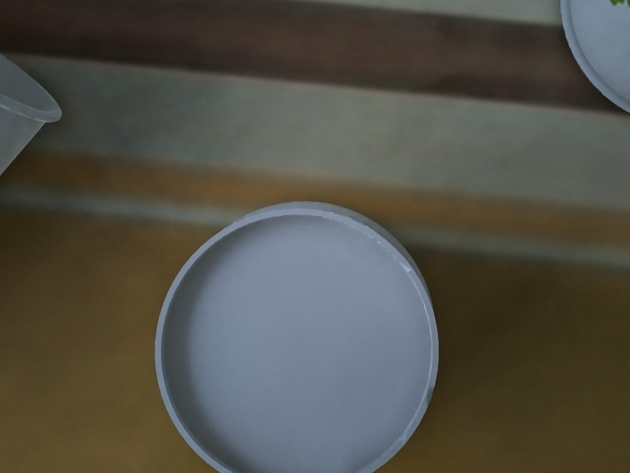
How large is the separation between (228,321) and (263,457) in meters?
0.026

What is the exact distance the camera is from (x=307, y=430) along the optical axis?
155mm

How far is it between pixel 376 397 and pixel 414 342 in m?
0.012

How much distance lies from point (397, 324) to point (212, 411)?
0.125ft

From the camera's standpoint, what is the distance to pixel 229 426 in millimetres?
155

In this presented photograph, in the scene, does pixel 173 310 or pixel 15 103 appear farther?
pixel 15 103

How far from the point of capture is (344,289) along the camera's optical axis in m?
0.157

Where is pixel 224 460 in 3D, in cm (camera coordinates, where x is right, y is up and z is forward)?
(-1.7, -4.1, 15.5)

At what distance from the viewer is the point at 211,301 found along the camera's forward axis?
0.157m

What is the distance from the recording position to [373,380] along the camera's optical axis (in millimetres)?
156

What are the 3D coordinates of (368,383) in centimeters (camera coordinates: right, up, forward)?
(1.0, -2.7, 15.6)

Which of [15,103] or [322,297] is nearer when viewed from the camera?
[322,297]

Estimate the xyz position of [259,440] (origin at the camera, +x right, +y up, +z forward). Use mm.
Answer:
(-10, -38, 155)

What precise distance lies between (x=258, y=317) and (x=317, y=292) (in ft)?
0.039

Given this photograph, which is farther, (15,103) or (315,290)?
(15,103)

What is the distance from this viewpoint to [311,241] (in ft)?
0.517

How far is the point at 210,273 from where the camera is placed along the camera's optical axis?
0.157 meters

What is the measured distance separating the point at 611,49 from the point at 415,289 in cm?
10.9

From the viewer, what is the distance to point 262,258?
157 millimetres

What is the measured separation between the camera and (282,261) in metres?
0.157
